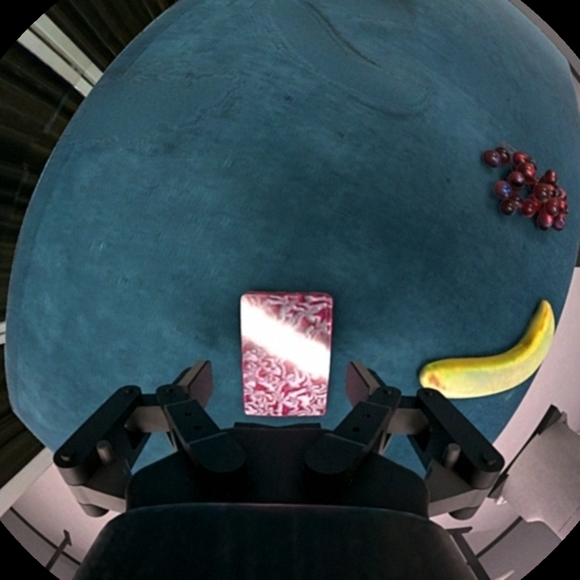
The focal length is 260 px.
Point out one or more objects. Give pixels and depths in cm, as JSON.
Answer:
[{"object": "yellow banana", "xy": [488, 379], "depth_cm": 16.3}, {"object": "dark red grapes", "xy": [556, 211], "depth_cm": 13.6}]

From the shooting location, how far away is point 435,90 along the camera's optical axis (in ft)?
0.53

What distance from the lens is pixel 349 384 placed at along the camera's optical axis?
13.7cm

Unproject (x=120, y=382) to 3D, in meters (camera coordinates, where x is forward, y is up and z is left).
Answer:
(0.179, -0.080, 0.148)

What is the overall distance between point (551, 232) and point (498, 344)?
0.16 meters

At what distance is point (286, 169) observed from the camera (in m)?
0.17

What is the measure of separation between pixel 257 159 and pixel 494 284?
0.23 meters

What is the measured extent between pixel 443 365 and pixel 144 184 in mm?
277

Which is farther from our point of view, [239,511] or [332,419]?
[332,419]

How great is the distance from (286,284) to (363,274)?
2.16 inches

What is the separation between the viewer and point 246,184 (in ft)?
0.55

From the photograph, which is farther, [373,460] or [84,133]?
[84,133]

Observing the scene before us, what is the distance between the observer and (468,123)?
165 mm

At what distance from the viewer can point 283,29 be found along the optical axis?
150 mm

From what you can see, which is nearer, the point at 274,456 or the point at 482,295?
the point at 274,456

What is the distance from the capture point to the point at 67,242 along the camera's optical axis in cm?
16.5

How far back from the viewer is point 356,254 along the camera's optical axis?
17.5 cm

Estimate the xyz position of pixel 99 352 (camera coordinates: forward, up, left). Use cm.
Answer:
(17.6, -5.4, 16.7)
